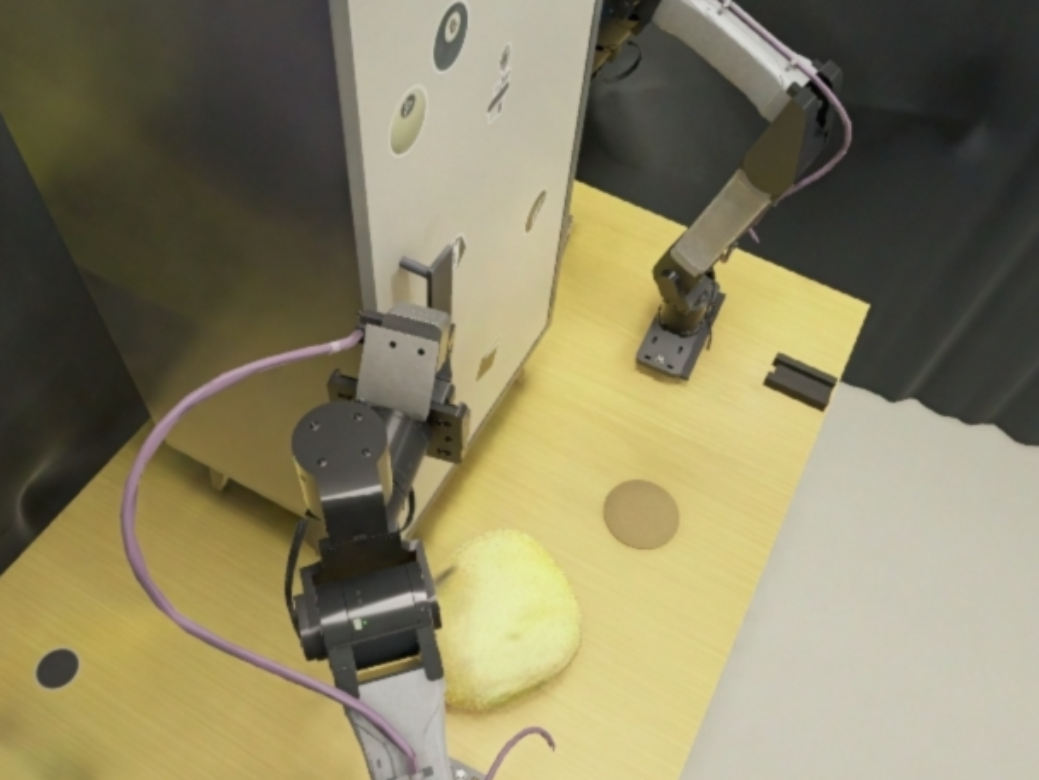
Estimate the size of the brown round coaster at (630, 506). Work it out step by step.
True span ≈ 10.0 cm
Edges: (604, 514), (679, 514)
Apparent span = 679 - 604 = 75 px
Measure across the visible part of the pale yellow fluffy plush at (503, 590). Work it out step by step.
True span ≈ 18.9 cm
Edges: (496, 530), (518, 699)
Apparent span = √((518 - 496)² + (699 - 530)²) = 170 px
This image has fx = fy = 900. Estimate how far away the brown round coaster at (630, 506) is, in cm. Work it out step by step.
Distance = focal length × true span / apparent span = 900 × 10.0 / 75 = 120.0 cm
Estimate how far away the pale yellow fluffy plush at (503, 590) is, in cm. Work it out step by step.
Distance = focal length × true span / apparent span = 900 × 18.9 / 170 = 100.1 cm
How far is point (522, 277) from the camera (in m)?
0.992
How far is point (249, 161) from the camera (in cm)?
57.5
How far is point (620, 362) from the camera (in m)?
1.342
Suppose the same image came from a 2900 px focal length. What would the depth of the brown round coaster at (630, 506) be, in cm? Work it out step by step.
Distance = focal length × true span / apparent span = 2900 × 10.0 / 75 = 386.7 cm
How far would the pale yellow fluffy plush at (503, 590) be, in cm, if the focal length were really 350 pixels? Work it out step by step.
Distance = focal length × true span / apparent span = 350 × 18.9 / 170 = 38.9 cm
